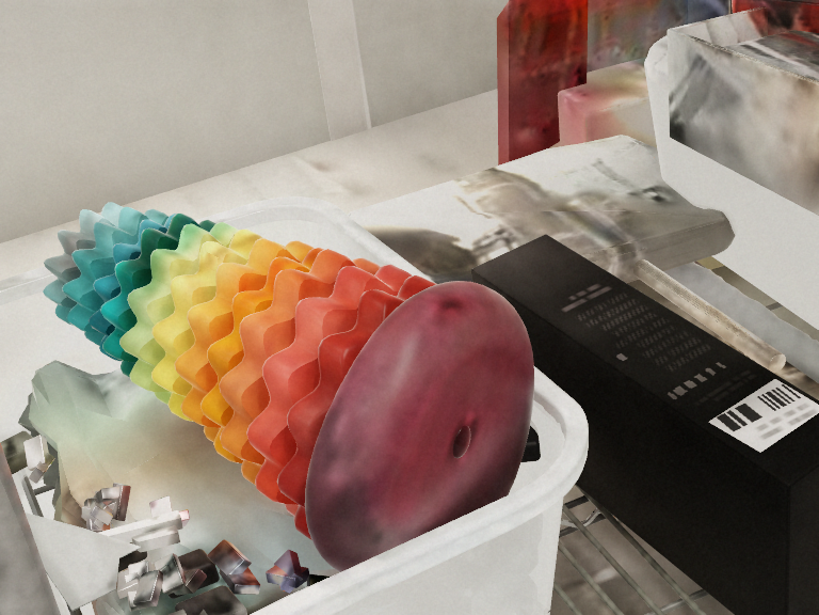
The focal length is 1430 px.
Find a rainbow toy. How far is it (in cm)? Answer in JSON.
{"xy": [302, 398], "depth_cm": 69.4}
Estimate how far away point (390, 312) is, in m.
0.699
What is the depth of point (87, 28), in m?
1.457
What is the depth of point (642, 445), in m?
0.830
